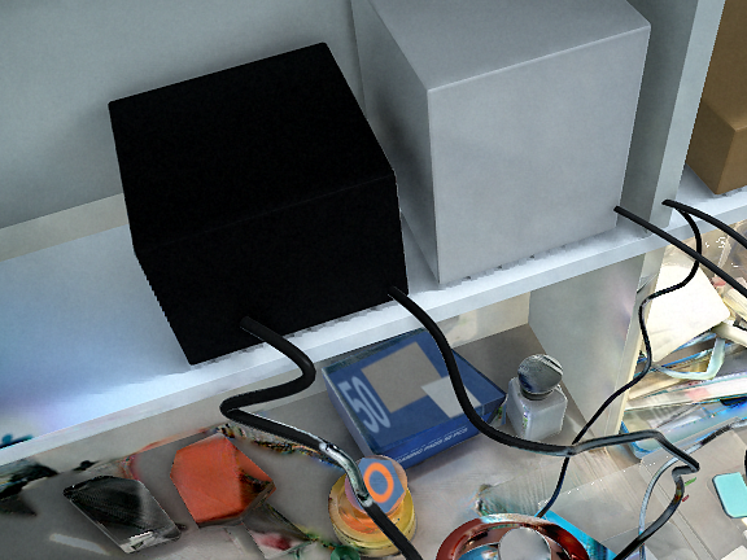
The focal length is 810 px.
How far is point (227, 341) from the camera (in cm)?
51.0
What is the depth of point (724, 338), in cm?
81.7
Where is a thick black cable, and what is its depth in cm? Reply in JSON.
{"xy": [555, 450], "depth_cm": 47.0}
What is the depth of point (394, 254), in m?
0.50
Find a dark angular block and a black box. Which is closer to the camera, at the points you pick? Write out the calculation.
Dark angular block: pixel (129, 529), depth ≈ 75.0 cm
Black box: pixel (302, 214), depth ≈ 45.2 cm
Depths: 45.2 < 75.0
Closer to the camera: black box
